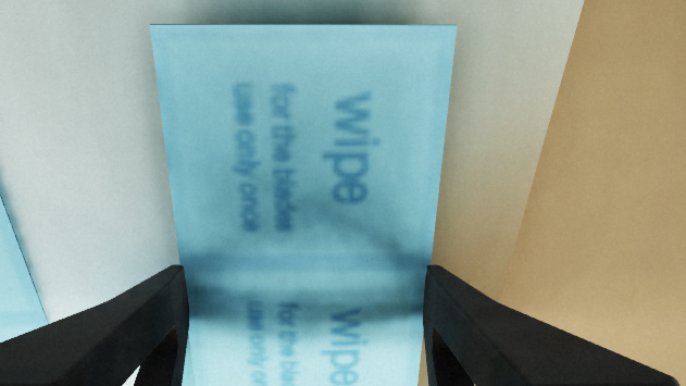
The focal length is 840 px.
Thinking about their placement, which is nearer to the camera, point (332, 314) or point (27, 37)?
point (27, 37)

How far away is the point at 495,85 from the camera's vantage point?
0.16m

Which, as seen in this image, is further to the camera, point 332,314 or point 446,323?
point 332,314

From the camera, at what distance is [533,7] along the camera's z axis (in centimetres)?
15.0

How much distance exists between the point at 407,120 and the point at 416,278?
0.04 m

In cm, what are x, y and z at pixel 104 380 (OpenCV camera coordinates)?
(-3.4, 2.6, 11.8)

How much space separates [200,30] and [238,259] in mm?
51

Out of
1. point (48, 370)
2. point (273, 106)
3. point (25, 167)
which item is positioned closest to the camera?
point (48, 370)

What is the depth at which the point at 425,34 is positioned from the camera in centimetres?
14.1

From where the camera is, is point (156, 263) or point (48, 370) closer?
point (48, 370)

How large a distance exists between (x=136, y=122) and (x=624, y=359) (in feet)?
0.33

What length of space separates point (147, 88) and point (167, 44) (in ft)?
0.07

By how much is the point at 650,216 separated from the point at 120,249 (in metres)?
0.11

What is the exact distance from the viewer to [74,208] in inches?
6.83

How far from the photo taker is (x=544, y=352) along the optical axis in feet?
0.37

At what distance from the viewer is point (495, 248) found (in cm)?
18.3

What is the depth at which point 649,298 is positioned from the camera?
194 mm

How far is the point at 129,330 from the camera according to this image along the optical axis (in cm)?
13.0

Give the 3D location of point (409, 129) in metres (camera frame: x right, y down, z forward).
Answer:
(0.012, -0.011, 0.152)

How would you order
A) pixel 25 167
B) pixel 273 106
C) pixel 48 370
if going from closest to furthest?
pixel 48 370, pixel 273 106, pixel 25 167

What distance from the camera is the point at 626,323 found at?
0.651ft

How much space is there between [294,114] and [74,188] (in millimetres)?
53

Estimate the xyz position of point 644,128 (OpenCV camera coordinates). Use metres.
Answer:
(0.060, -0.013, 0.168)
